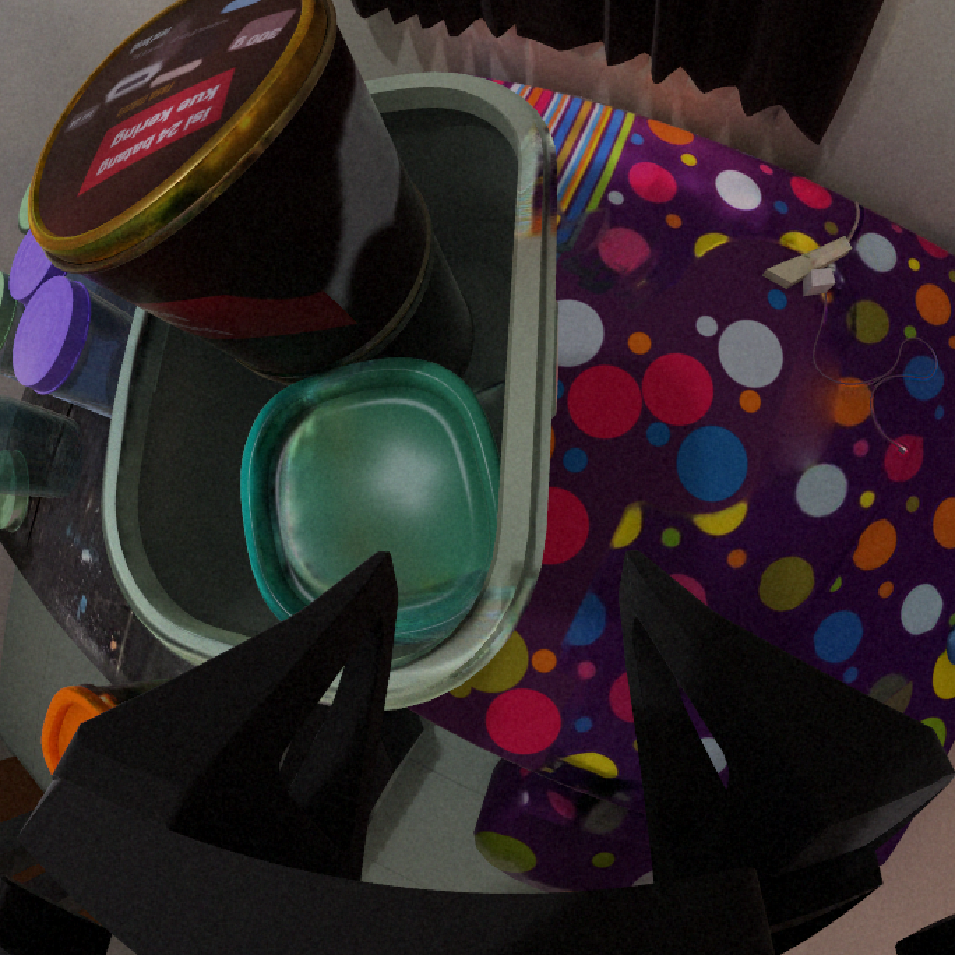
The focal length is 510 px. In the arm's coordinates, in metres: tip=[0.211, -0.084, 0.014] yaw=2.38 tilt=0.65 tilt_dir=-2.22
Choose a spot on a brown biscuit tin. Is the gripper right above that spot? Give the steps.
Brown biscuit tin: at (305, 298)
Spot straight below the gripper: (527, 554)
Error right in the picture ≈ -0.076 m
Error up in the picture ≈ 0.089 m
Picture right, in the arm's axes = (cos(yaw), sin(yaw)) = (cos(2.38), sin(2.38)) = (-0.724, 0.690)
Picture up, in the arm's axes = (-sin(yaw), cos(yaw)) = (-0.690, -0.724)
Move = error right × picture right + error up × picture up = -0.076 × (-0.724, 0.690) + 0.089 × (-0.690, -0.724) = (-0.006, -0.117) m
Target = tip + move = (0.211, -0.084) + (-0.006, -0.117) = (0.205, -0.201) m
Length of the move = √((-0.006)² + (-0.117)²) = 0.117 m
Lined up (within 0.02 m)? 0.117 ≥ 0.02, so no
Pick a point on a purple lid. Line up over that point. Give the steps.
Purple lid: at (42, 362)
Spot straight below the gripper: (527, 554)
Error right in the picture ≈ -0.366 m
Error up in the picture ≈ 0.108 m
Picture right, in the arm's axes = (cos(yaw), sin(yaw)) = (cos(2.38), sin(2.38)) = (-0.724, 0.690)
Picture up, in the arm's axes = (-sin(yaw), cos(yaw)) = (-0.690, -0.724)
Move = error right × picture right + error up × picture up = -0.366 × (-0.724, 0.690) + 0.108 × (-0.690, -0.724) = (0.190, -0.331) m
Target = tip + move = (0.211, -0.084) + (0.190, -0.331) = (0.401, -0.415) m
Length of the move = √(0.190² + (-0.331)²) = 0.382 m
Lined up before moving (within 0.02 m)? 0.382 ≥ 0.02, so no
